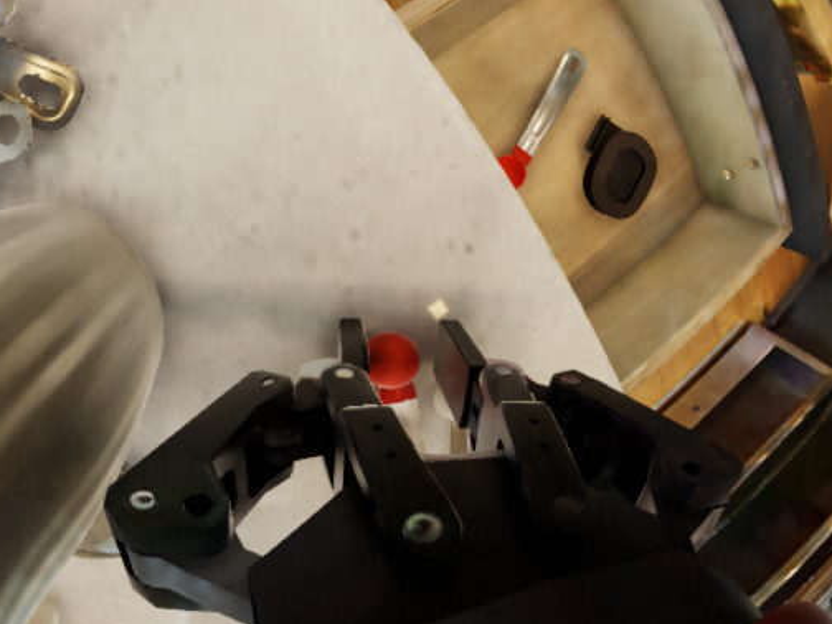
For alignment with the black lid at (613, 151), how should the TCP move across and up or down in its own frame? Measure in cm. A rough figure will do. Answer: In the tool frame, pointing the fingers straight at the black lid at (613, 151) calls for a shift of 18 cm right and 6 cm up.
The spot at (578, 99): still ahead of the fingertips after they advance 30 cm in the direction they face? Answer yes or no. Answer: No
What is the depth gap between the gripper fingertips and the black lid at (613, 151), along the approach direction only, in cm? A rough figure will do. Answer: Approx. 15 cm.
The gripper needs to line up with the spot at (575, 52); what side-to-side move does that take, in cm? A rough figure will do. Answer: Estimate: 15 cm right.
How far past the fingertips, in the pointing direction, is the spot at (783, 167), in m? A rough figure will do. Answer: 0.08 m more.
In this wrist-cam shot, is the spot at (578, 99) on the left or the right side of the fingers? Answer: Confirmed: right.
